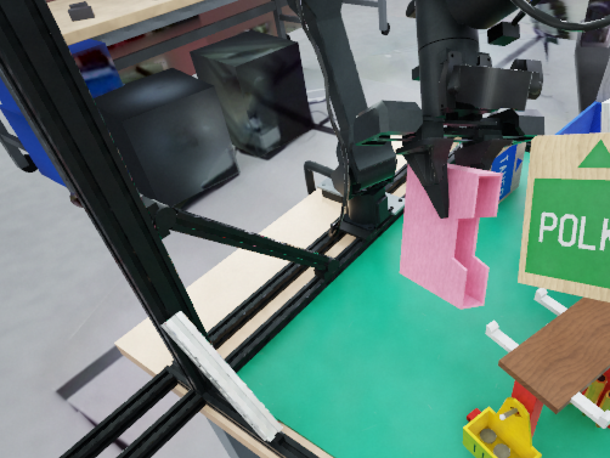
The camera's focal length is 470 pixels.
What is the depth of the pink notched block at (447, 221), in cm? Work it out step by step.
Physical size ≈ 12.9 cm
Edge pixels: (437, 295), (455, 165)
Apparent size = sqrt((455 - 437)^2 + (295 - 165)^2) = 131 px
Depth = focal length * physical size / apparent size = 470 * 12.9 / 131 = 46.3 cm
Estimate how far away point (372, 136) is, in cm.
40.4
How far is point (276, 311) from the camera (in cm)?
65.8
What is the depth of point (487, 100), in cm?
37.8
